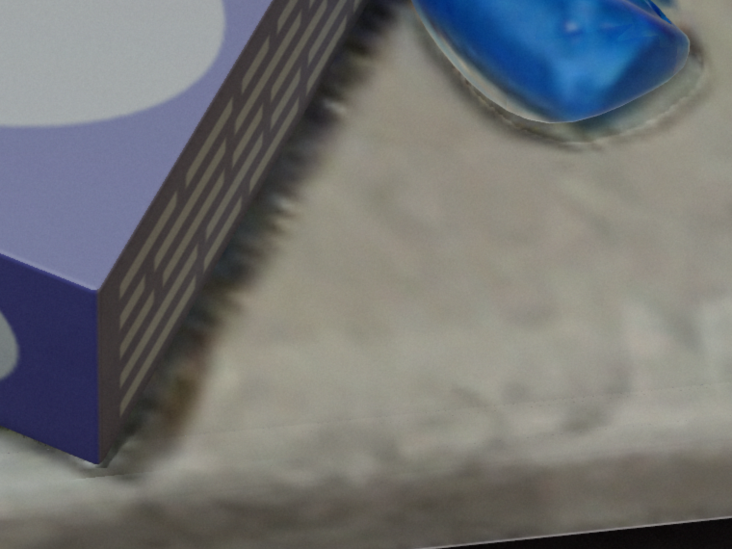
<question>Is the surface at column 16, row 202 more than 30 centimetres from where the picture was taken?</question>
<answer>yep</answer>
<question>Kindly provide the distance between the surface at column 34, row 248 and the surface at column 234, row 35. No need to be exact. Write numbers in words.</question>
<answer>six centimetres</answer>
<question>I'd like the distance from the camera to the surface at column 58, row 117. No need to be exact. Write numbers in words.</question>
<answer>fifty-eight centimetres</answer>
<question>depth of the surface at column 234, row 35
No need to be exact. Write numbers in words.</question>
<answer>sixty centimetres</answer>
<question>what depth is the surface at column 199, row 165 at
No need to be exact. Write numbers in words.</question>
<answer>fifty-nine centimetres</answer>
